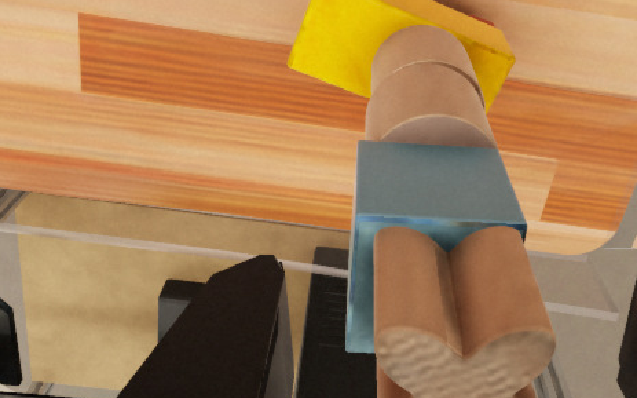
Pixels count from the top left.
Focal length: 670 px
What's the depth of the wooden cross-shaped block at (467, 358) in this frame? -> 9.1 cm
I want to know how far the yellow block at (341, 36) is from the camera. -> 18.5 cm
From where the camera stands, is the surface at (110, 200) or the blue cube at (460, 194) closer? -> the blue cube at (460, 194)
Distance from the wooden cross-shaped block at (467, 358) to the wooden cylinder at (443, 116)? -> 5.5 cm
